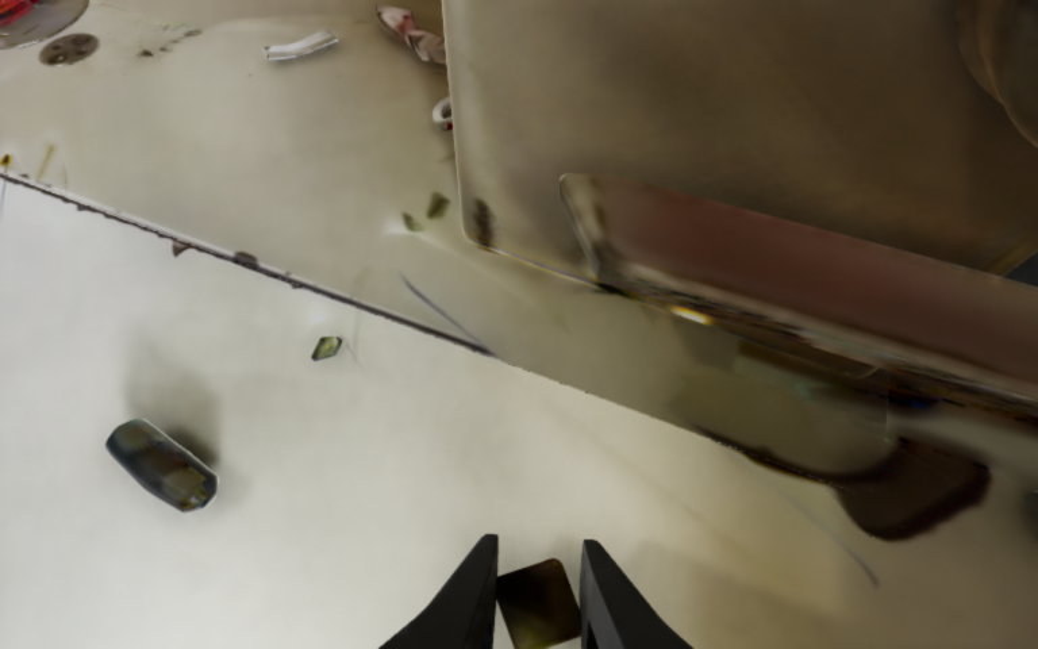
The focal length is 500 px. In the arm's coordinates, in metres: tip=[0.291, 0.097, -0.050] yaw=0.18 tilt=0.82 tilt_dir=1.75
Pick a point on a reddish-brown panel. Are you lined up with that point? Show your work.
Reddish-brown panel: pixel (685, 239)
Spot straight below the gripper: (536, 568)
Gap right in the image ≈ 0.026 m
Gap up in the image ≈ 0.053 m
Image right, in the arm's axes = (cos(yaw), sin(yaw)) = (cos(0.18), sin(0.18)) = (0.984, 0.179)
Image up, in the arm's axes = (-sin(yaw), cos(yaw)) = (-0.179, 0.984)
Move = gap right * image right + gap up * image up = 0.026 * (0.984, 0.179) + 0.053 * (-0.179, 0.984) = (0.016, 0.057) m
Goal = tip + move = (0.291, 0.097) + (0.016, 0.057) = (0.307, 0.154) m
Distance to move = sqrt(0.016^2 + 0.057^2) = 0.059 m
Lined up (within 0.02 m)? 0.059 >= 0.02, so no
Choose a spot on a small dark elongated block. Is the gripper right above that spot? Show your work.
Small dark elongated block: pixel (143, 453)
Spot straight below the gripper: (536, 568)
Gap right in the image ≈ -0.100 m
Gap up in the image ≈ 0.020 m
Image right, in the arm's axes = (cos(yaw), sin(yaw)) = (cos(0.18), sin(0.18)) = (0.984, 0.179)
Image up, in the arm's axes = (-sin(yaw), cos(yaw)) = (-0.179, 0.984)
Move = gap right * image right + gap up * image up = -0.100 * (0.984, 0.179) + 0.020 * (-0.179, 0.984) = (-0.102, 0.002) m
Goal = tip + move = (0.291, 0.097) + (-0.102, 0.002) = (0.189, 0.099) m
Distance to move = sqrt((-0.102)^2 + 0.002^2) = 0.102 m
Lined up (within 0.02 m)? 0.102 >= 0.02, so no
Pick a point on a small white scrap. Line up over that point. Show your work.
Small white scrap: pixel (280, 50)
Spot straight below the gripper: (536, 568)
Gap right in the image ≈ -0.121 m
Gap up in the image ≈ 0.205 m
Image right, in the arm's axes = (cos(yaw), sin(yaw)) = (cos(0.18), sin(0.18)) = (0.984, 0.179)
Image up, in the arm's axes = (-sin(yaw), cos(yaw)) = (-0.179, 0.984)
Move = gap right * image right + gap up * image up = -0.121 * (0.984, 0.179) + 0.205 * (-0.179, 0.984) = (-0.156, 0.180) m
Goal = tip + move = (0.291, 0.097) + (-0.156, 0.180) = (0.135, 0.277) m
Distance to move = sqrt((-0.156)^2 + 0.180^2) = 0.238 m
Lined up already (within 0.02 m)? 0.238 >= 0.02, so no
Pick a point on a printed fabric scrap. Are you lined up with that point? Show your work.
Printed fabric scrap: pixel (391, 19)
Spot straight below the gripper: (536, 568)
Gap right in the image ≈ -0.073 m
Gap up in the image ≈ 0.224 m
Image right, in the arm's axes = (cos(yaw), sin(yaw)) = (cos(0.18), sin(0.18)) = (0.984, 0.179)
Image up, in the arm's axes = (-sin(yaw), cos(yaw)) = (-0.179, 0.984)
Move = gap right * image right + gap up * image up = -0.073 * (0.984, 0.179) + 0.224 * (-0.179, 0.984) = (-0.112, 0.207) m
Goal = tip + move = (0.291, 0.097) + (-0.112, 0.207) = (0.179, 0.304) m
Distance to move = sqrt((-0.112)^2 + 0.207^2) = 0.235 m
Lined up (within 0.02 m)? 0.235 >= 0.02, so no
